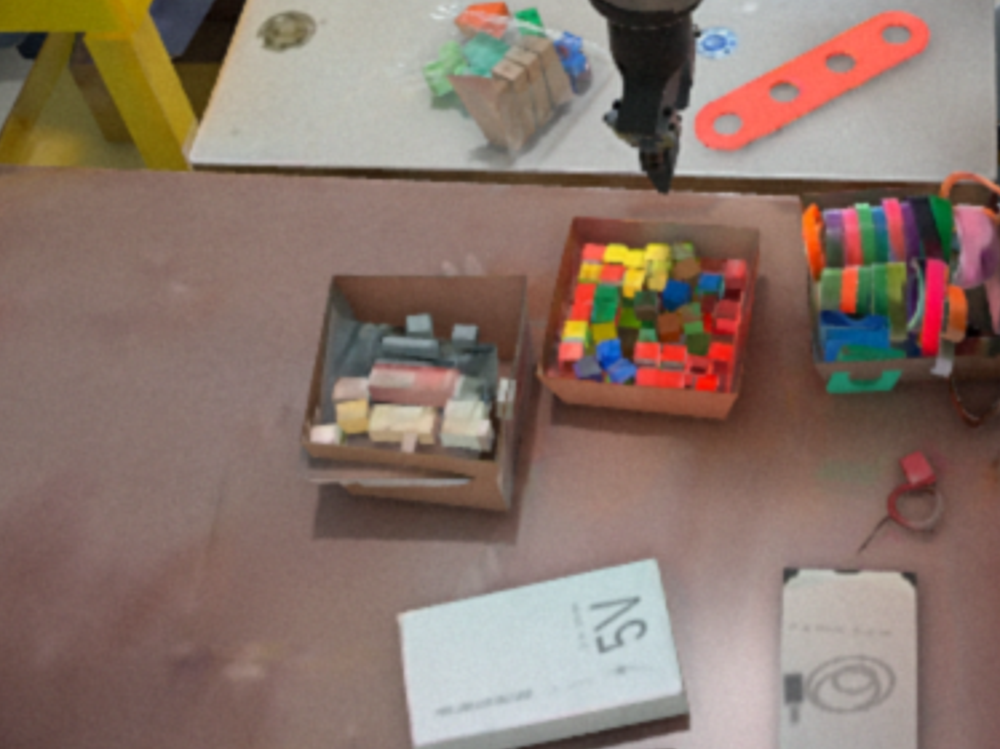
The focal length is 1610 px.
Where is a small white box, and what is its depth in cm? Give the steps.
Position in the image: (463, 672)
Endpoints: (406, 689), (673, 635)
Span in the image = sqrt((673 - 406)**2 + (689 - 635)**2) = 272 px
Physical span ~ 15.2 cm
Depth = focal length * physical span / span in the image = 1610 * 15.2 / 272 = 90.0 cm
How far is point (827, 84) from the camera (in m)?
1.200
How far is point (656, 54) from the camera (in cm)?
91.6
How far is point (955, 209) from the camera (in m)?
1.048
